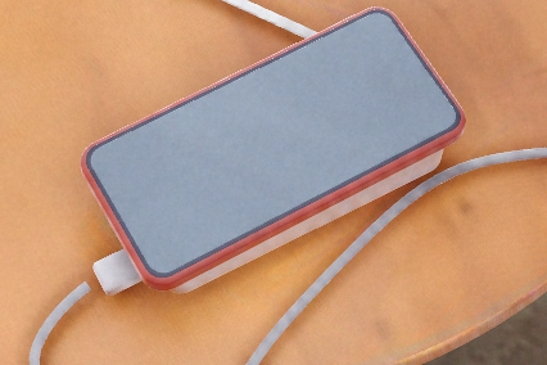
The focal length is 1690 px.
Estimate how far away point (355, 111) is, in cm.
77.5
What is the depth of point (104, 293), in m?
0.774
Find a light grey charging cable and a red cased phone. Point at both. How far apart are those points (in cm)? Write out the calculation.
Light grey charging cable: at (516, 154), depth ≈ 80.4 cm
Red cased phone: at (170, 198), depth ≈ 75.3 cm
Gap across the image ≈ 16.5 cm
Depth gap = 80.4 - 75.3 = 5.1 cm
Straight-line distance = sqrt(gap across the image^2 + depth gap^2) = sqrt(16.5^2 + 5.1^2) = 17.3 cm
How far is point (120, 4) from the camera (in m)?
0.853
